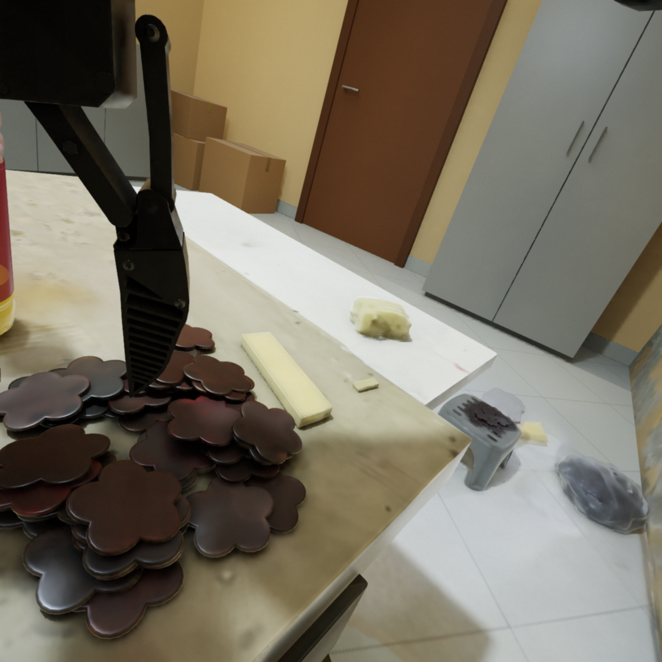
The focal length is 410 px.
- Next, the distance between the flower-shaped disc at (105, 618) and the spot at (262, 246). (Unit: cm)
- 45.1cm
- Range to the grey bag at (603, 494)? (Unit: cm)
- 113.1cm
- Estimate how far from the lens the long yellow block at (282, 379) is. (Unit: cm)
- 27.1cm
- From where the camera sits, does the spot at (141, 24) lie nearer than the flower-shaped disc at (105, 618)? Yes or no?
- Yes
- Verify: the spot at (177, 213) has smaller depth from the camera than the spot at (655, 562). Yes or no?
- Yes
